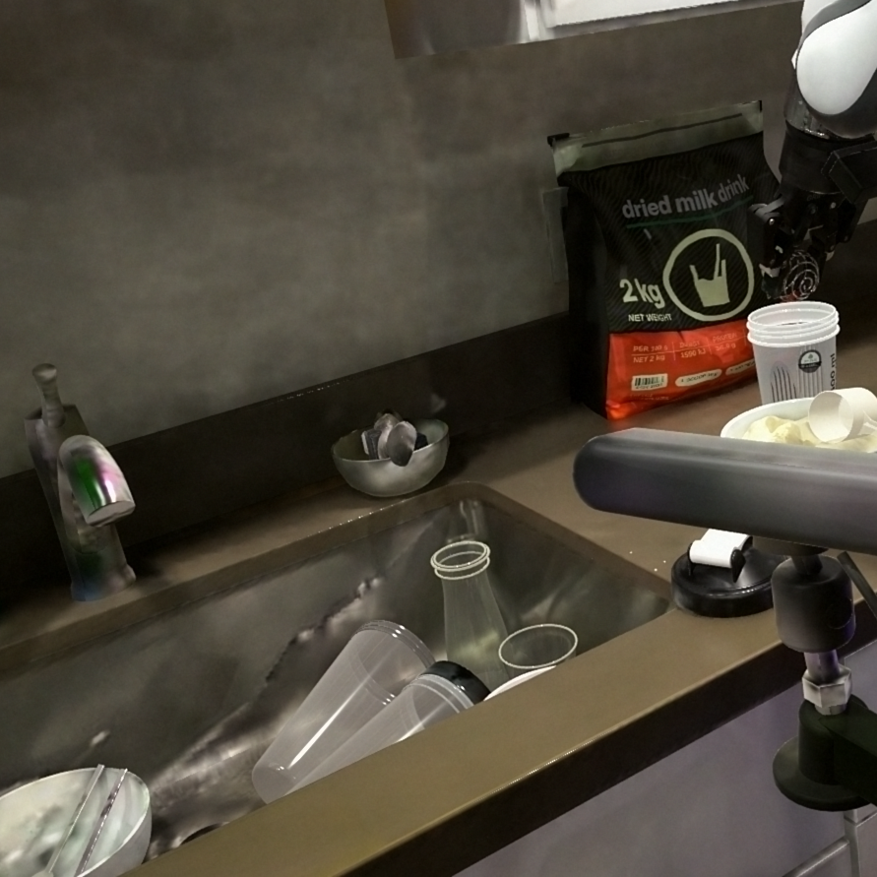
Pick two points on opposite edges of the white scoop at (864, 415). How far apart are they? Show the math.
True size ~ 4.2 cm
Edge pixels: (863, 436), (867, 389)
Apparent size = sqrt((867 - 863)**2 + (436 - 389)**2) = 47 px
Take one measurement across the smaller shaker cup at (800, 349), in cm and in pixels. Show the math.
True size ~ 8.1 cm
Edge pixels: (755, 357), (835, 344)
Apparent size = sqrt((835 - 755)**2 + (357 - 344)**2) = 81 px
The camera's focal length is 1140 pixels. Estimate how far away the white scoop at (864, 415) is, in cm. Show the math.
Distance from the camera = focal length * true size / apparent size = 1140 * 4.2 / 47 = 101.9 cm
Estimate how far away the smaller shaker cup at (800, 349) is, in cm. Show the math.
Distance from the camera = focal length * true size / apparent size = 1140 * 8.1 / 81 = 114.0 cm
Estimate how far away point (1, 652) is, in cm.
99.2
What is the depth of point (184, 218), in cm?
115.3
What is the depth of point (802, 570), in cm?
42.2
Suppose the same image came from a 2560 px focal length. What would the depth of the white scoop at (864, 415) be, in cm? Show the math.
Distance from the camera = focal length * true size / apparent size = 2560 * 4.2 / 47 = 228.8 cm
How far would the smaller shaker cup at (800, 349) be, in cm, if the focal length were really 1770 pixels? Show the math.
Distance from the camera = focal length * true size / apparent size = 1770 * 8.1 / 81 = 177.0 cm
